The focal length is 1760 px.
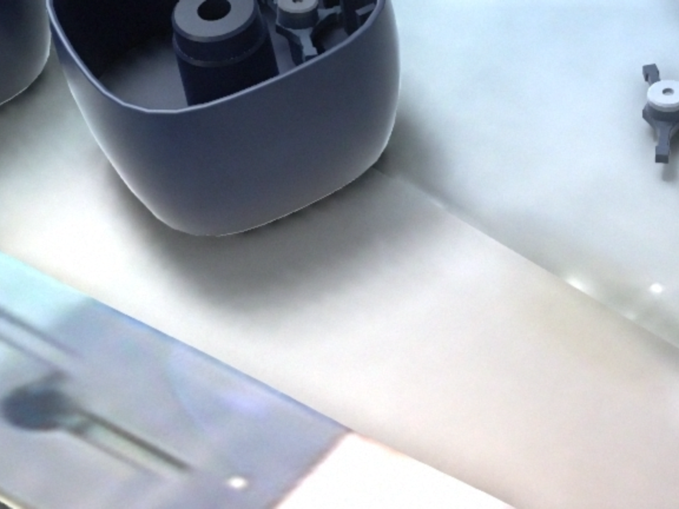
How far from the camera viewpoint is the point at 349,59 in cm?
44.9

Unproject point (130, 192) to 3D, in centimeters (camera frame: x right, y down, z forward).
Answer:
(-6.0, -1.8, 50.0)

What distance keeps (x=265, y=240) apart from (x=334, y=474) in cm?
9.1

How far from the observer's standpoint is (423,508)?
1.325 ft

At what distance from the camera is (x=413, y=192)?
0.486 m

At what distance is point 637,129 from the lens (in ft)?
1.612

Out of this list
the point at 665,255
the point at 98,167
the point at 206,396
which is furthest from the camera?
the point at 98,167

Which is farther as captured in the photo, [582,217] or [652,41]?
[652,41]

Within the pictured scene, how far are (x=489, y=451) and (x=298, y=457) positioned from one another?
48mm

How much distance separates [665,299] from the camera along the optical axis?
0.451m

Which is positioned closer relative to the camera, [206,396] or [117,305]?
[206,396]

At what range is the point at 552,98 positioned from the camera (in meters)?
0.504

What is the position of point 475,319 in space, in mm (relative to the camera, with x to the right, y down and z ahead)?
(35, 17, 454)

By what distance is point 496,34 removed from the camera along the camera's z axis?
0.524m

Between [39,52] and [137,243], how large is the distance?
76 millimetres

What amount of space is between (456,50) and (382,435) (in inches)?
5.49

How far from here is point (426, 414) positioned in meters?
0.437

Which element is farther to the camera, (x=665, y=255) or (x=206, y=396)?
(x=665, y=255)

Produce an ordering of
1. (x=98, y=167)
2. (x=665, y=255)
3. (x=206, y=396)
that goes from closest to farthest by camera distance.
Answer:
1. (x=206, y=396)
2. (x=665, y=255)
3. (x=98, y=167)

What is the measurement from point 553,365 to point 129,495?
0.113 m

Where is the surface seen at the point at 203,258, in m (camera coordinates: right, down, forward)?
(-0.037, 0.001, 0.480)

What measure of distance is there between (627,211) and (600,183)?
13 mm

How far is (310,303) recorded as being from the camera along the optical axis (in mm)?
465
